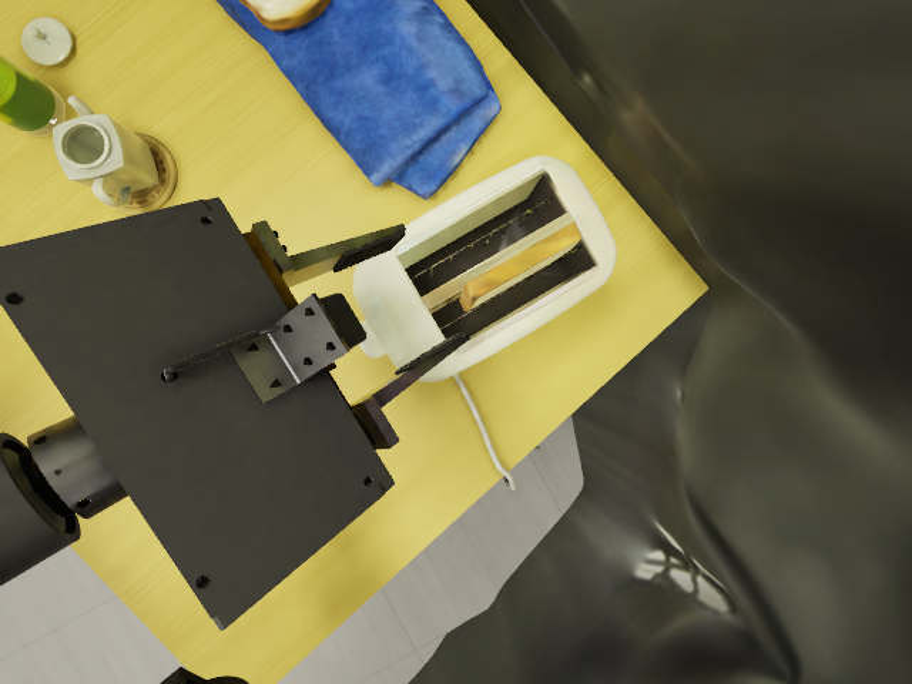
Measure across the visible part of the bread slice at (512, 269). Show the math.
Actual size: about 12.2 cm
Opposite edges: (458, 301), (579, 232)
Size in pixels = sqrt((579 - 458)^2 + (301 - 232)^2) = 139 px
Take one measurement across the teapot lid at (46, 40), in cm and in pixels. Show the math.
Actual size: about 5.6 cm
Opposite edges: (30, 58), (63, 24)
Size in pixels = sqrt((63 - 30)^2 + (58 - 24)^2) = 47 px
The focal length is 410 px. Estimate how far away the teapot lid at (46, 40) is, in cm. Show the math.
Distance from the camera = focal length * actual size / size in pixels = 410 * 5.6 / 47 = 48.9 cm
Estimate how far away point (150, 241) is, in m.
0.165
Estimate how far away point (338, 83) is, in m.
0.474
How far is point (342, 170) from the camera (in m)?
0.507
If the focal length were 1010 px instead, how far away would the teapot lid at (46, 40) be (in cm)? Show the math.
Distance from the camera = focal length * actual size / size in pixels = 1010 * 5.6 / 47 = 120.3 cm
